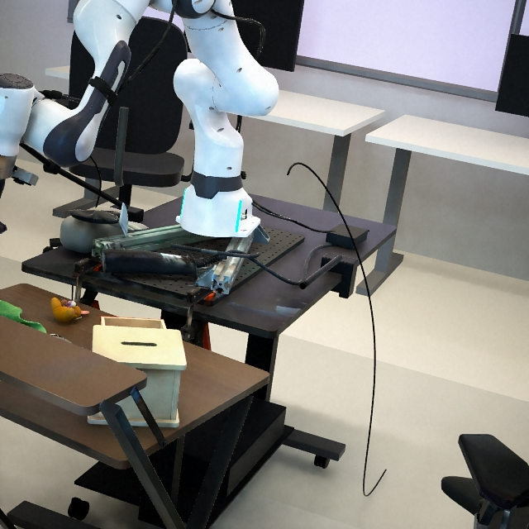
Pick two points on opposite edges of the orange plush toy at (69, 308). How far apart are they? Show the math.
Actual span ~ 4.3 cm
Endpoints: (67, 321), (71, 300)
Span in pixels = sqrt((71 - 67)**2 + (321 - 300)**2) = 21 px
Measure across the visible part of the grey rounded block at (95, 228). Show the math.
Actual span ~ 18.1 cm
Endpoints: (59, 234), (138, 223)
Span in pixels = sqrt((138 - 59)**2 + (234 - 223)**2) = 80 px
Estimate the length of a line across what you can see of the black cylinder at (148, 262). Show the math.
Actual span ~ 22.6 cm
Endpoints: (101, 261), (207, 264)
Span in pixels = sqrt((207 - 101)**2 + (264 - 261)**2) = 106 px
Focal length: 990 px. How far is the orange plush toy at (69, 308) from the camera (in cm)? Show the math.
Distance = focal length * actual span / span in pixels = 990 * 4.3 / 21 = 202.7 cm
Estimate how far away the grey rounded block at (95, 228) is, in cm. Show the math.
Distance = focal length * actual span / span in pixels = 990 * 18.1 / 80 = 224.0 cm
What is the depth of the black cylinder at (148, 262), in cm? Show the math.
Distance = focal length * actual span / span in pixels = 990 * 22.6 / 106 = 211.1 cm
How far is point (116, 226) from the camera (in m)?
2.22
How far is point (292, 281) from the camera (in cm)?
221.3
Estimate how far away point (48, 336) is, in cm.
155.8
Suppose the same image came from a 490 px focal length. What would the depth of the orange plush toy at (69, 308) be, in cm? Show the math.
Distance = focal length * actual span / span in pixels = 490 * 4.3 / 21 = 100.3 cm
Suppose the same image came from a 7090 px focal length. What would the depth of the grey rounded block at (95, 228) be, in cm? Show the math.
Distance = focal length * actual span / span in pixels = 7090 * 18.1 / 80 = 1604.1 cm
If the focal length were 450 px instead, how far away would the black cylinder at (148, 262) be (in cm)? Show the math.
Distance = focal length * actual span / span in pixels = 450 * 22.6 / 106 = 95.9 cm
